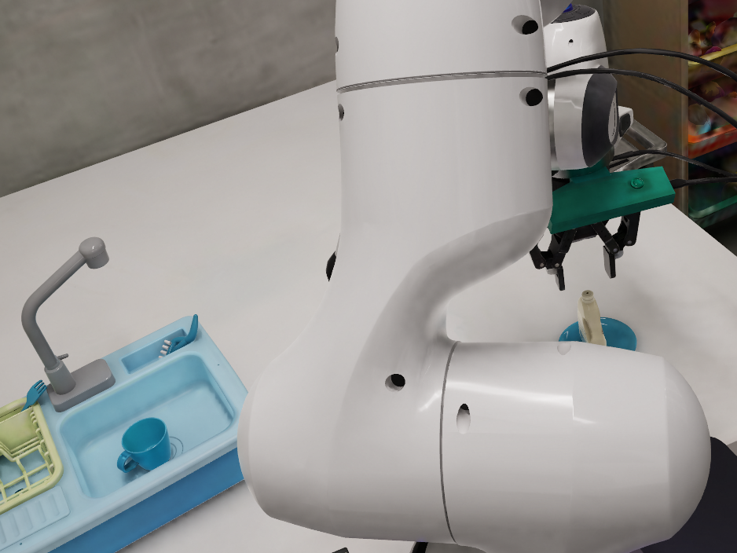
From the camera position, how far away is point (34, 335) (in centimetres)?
114.2

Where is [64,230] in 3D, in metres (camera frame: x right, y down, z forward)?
(-0.572, -0.087, 1.746)

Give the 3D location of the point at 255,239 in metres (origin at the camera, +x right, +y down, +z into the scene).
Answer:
(-0.193, -0.062, 1.585)

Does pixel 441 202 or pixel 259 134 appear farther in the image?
pixel 259 134

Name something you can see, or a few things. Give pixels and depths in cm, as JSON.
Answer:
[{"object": "cream toy soap bottle", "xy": [589, 309], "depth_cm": 115.7}, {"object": "grey toy faucet", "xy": [79, 390], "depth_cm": 119.8}, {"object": "blue cup", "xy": [146, 438], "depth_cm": 119.2}]

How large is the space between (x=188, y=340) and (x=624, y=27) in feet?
4.24

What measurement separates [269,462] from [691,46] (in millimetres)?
1693

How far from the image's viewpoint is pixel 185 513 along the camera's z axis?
1.15m

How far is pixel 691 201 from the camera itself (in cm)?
228.1

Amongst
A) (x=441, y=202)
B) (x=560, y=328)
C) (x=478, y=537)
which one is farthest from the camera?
(x=560, y=328)

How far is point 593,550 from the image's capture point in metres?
0.47

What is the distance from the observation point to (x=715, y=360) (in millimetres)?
1160

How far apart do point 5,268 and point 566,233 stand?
1.08 meters

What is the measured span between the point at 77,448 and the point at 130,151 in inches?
34.77

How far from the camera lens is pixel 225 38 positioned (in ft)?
6.15

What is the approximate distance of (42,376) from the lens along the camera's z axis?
1.42m

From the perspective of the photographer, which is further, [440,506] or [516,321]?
[516,321]

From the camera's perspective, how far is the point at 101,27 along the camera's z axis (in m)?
1.79
